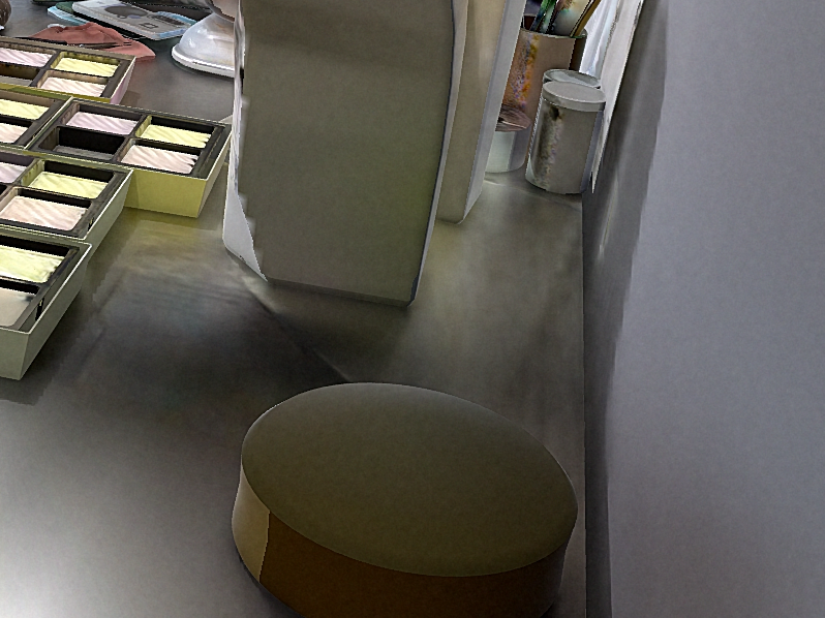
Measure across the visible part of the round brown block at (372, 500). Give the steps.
Actual size ≈ 21.0 cm
Edges: (235, 500), (576, 500)
Size in the image = 576 − 235 = 341 px
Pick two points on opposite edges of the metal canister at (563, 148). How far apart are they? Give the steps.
Actual size ≈ 12.7 cm
Edges: (555, 193), (576, 82)
Size in the image = √((576 − 555)² + (193 − 82)²) = 113 px
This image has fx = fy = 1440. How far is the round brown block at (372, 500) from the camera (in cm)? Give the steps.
Distance from the camera = focal length × actual size ÷ size in the image = 1440 × 21.0 ÷ 341 = 88.7 cm
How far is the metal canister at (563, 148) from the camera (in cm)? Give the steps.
Distance from the camera = focal length × actual size ÷ size in the image = 1440 × 12.7 ÷ 113 = 161.8 cm
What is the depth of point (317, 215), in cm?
125.2
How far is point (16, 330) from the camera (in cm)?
105.1
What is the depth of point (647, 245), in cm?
116.3
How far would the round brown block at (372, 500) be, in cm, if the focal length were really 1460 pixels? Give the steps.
Distance from the camera = focal length × actual size ÷ size in the image = 1460 × 21.0 ÷ 341 = 89.9 cm
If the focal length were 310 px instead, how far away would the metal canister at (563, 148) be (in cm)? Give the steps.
Distance from the camera = focal length × actual size ÷ size in the image = 310 × 12.7 ÷ 113 = 34.8 cm
